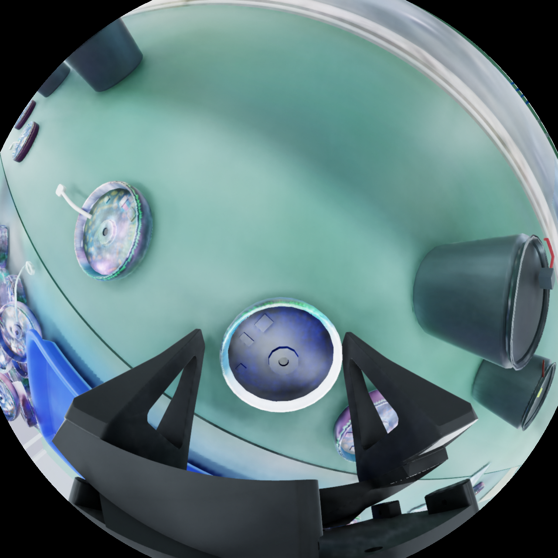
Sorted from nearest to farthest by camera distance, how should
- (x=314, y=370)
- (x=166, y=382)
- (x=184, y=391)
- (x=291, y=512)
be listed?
(x=291, y=512) → (x=166, y=382) → (x=184, y=391) → (x=314, y=370)

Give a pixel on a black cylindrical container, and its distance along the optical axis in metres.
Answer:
(476, 294), 0.064 metres

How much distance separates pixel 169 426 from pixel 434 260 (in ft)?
0.549

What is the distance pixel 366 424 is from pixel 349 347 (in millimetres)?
41

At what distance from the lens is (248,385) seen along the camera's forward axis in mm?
106

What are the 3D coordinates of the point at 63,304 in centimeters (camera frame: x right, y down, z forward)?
(-17.9, 2.1, 10.9)

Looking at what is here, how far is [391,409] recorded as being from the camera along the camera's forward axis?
0.367ft

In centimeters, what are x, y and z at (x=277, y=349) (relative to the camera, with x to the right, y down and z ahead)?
(-0.1, 3.6, 10.3)

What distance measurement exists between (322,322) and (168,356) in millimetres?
74

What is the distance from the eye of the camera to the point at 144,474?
2.5cm

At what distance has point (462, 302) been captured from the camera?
7.3 cm

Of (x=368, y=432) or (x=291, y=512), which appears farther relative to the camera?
(x=368, y=432)

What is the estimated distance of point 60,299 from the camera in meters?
0.108

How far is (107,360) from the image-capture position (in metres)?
0.112

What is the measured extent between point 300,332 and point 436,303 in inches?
3.05

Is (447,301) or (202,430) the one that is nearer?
(447,301)

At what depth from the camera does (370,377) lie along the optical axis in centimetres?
7.5

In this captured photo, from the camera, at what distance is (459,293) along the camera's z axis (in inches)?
2.95
